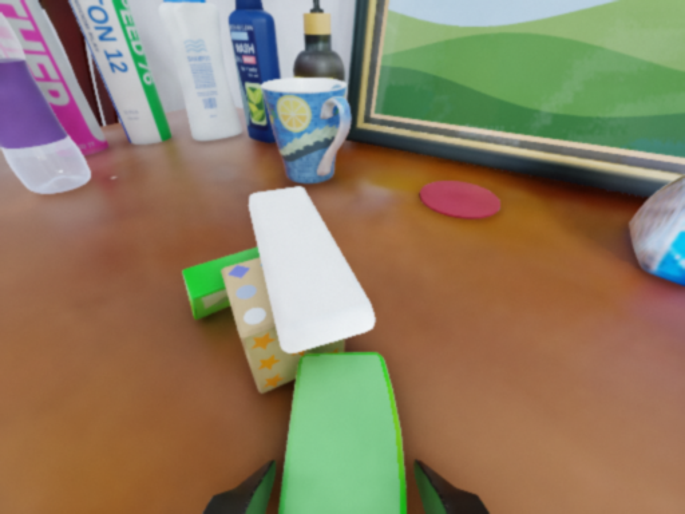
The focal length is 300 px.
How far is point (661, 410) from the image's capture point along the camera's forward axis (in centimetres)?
15.8

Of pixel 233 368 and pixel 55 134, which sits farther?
pixel 55 134

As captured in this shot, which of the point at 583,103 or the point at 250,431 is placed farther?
the point at 583,103

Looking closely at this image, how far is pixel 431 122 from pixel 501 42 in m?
0.114

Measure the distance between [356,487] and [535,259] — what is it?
9.21 inches

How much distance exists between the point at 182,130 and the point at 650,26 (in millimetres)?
653

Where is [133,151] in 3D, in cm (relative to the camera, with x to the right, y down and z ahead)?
(-32.6, -16.4, 46.3)

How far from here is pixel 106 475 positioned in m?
0.135

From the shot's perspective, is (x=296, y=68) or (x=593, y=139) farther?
(x=296, y=68)

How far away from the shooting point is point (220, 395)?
164 mm

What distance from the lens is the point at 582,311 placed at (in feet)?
0.695

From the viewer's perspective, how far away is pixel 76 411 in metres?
0.157

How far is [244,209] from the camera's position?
324 millimetres

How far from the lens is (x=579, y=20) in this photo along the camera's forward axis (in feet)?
1.027

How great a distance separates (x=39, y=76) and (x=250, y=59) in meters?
0.267

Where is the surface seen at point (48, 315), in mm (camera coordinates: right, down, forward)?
(-205, 41, 207)

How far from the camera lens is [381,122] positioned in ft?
1.511
